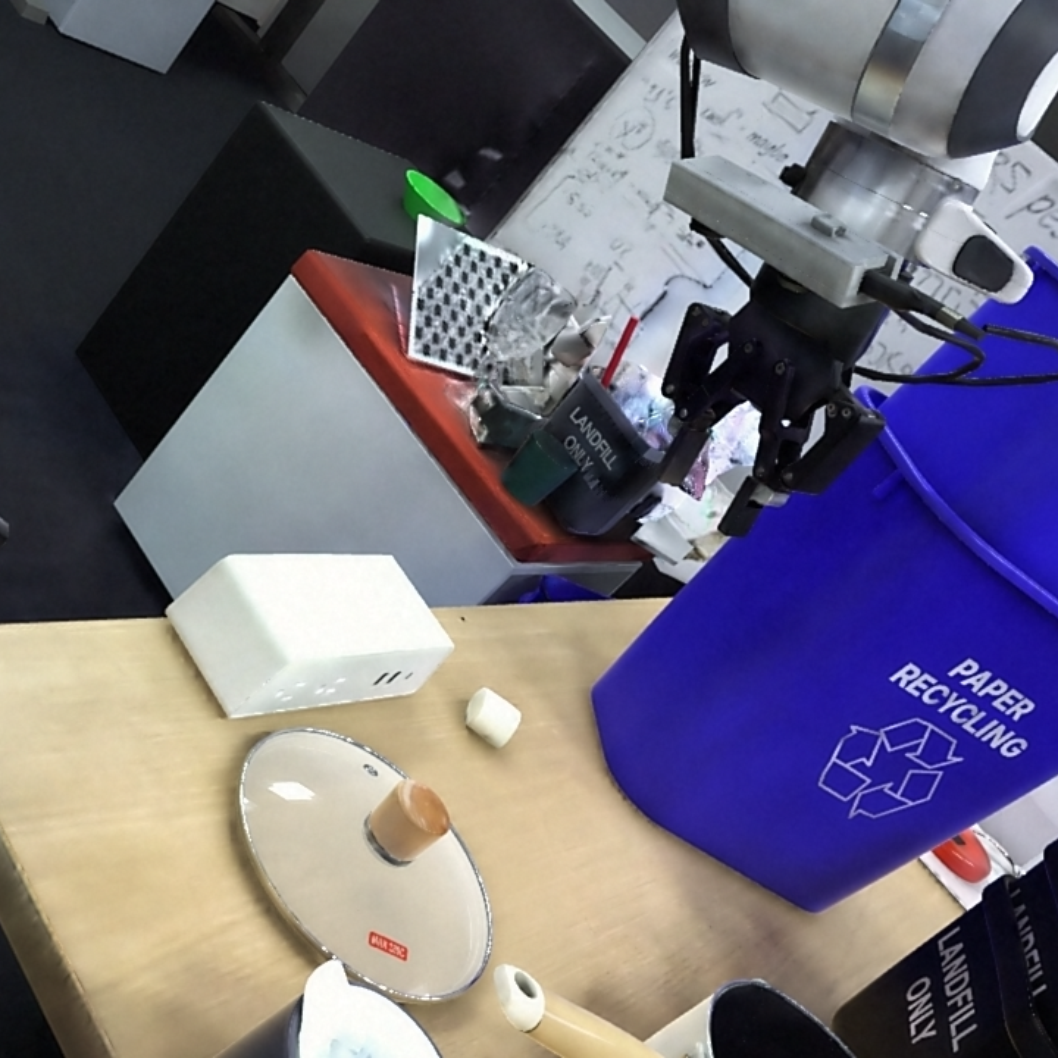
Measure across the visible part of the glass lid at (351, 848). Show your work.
Real size ≈ 16.7 cm
Opposite edges: (287, 728), (435, 1003)
Size in pixels = √((435 - 287)² + (1003 - 728)²) = 312 px
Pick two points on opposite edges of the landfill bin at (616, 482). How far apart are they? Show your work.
Real size ≈ 16.2 cm
Opposite edges: (555, 409), (628, 510)
Size in pixels = √((628 - 555)² + (510 - 409)²) = 125 px
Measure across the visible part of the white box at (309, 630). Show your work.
Real size ≈ 9.1 cm
Opposite edges: (299, 554), (320, 706)
Size in pixels = √((320 - 299)² + (706 - 554)²) = 153 px
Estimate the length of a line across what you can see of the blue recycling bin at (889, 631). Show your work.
Real size ≈ 26.3 cm
Opposite edges: (709, 558), (990, 816)
Size in pixels = √((990 - 709)² + (816 - 558)²) = 381 px
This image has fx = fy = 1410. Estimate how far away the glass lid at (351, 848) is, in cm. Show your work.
Depth = focal length · real size / size in pixels = 1410 · 16.7 / 312 = 75.5 cm
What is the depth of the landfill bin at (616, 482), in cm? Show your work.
Depth = focal length · real size / size in pixels = 1410 · 16.2 / 125 = 182.7 cm
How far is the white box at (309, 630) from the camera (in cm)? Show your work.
Depth = focal length · real size / size in pixels = 1410 · 9.1 / 153 = 83.9 cm
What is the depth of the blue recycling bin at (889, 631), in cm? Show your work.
Depth = focal length · real size / size in pixels = 1410 · 26.3 / 381 = 97.3 cm
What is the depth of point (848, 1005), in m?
0.942
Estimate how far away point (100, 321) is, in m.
2.497
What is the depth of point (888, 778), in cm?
97.4
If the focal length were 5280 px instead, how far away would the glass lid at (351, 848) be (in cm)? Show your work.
Depth = focal length · real size / size in pixels = 5280 · 16.7 / 312 = 282.6 cm
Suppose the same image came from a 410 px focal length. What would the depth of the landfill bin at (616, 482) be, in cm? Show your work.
Depth = focal length · real size / size in pixels = 410 · 16.2 / 125 = 53.1 cm
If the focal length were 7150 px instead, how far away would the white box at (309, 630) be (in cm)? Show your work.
Depth = focal length · real size / size in pixels = 7150 · 9.1 / 153 = 425.3 cm
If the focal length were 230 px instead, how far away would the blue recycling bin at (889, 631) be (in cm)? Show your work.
Depth = focal length · real size / size in pixels = 230 · 26.3 / 381 = 15.9 cm
